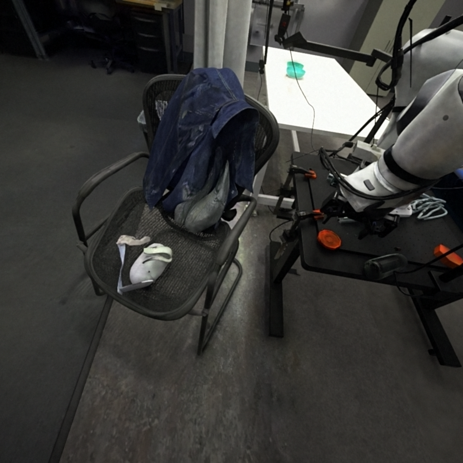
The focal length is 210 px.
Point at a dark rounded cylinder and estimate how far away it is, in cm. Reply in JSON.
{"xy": [398, 264], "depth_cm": 53.5}
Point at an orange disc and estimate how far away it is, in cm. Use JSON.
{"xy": [326, 242], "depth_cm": 58.6}
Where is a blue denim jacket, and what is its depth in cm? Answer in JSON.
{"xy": [224, 119], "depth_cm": 63.2}
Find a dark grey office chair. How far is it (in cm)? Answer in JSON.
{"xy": [105, 280], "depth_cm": 78.6}
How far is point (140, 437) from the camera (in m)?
0.839
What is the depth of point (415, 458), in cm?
90.2
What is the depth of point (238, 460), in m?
0.833
